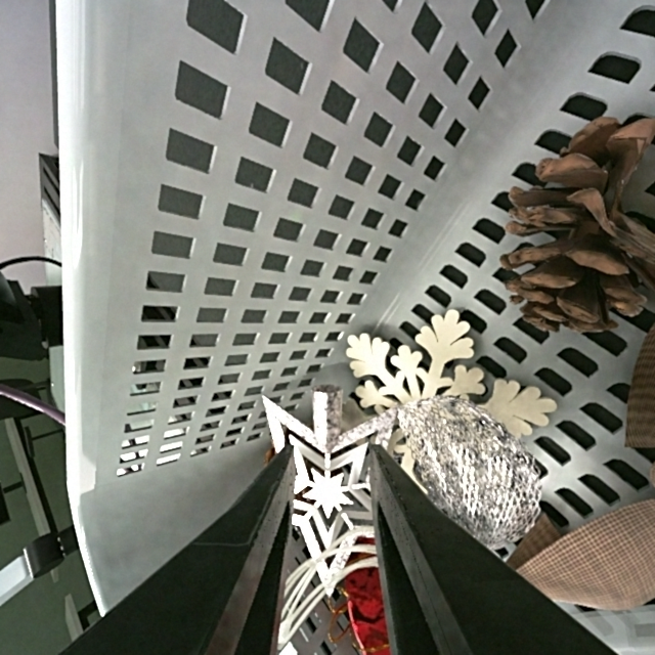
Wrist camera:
- In this picture, how far from the camera is the silver star ornament at 332,492 in centimeters? No need to be exact. Don't use digits.
- thirteen centimetres
- How far is point 551,91 from me, looking through this camera in centimeters? No need to be exact. Don't use digits.
- nine centimetres
- The light grey plastic basket at 154,519 is it farther from camera than the brown pine cone at 572,277? Return a boolean.
- true
